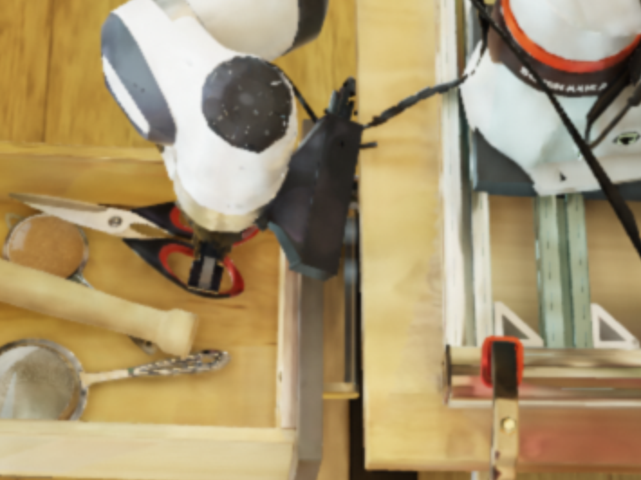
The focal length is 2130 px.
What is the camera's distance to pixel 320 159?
171.9 cm

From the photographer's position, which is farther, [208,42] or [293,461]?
[293,461]

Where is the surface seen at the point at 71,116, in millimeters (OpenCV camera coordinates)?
(-308, -153, 2639)

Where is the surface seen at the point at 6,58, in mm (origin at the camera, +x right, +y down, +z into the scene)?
(-393, -227, 2666)

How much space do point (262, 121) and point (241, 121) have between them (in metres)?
0.02

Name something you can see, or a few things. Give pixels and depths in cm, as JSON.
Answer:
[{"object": "scissors", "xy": [159, 213], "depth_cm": 187.4}, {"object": "mesh strainer", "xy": [60, 381], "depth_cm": 180.6}]

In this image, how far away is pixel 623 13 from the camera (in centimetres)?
141.5

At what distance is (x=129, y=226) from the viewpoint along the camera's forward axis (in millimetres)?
1874

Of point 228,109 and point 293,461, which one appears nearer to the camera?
point 228,109

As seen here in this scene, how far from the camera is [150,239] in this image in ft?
6.13

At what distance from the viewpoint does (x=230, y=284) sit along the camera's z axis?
1.90m

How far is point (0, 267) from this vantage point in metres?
1.84

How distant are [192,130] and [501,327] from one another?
31.5 cm

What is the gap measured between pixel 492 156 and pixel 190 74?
30.8cm

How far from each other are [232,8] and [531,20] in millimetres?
225

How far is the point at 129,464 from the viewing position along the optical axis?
5.888ft

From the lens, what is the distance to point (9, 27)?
105.73 inches
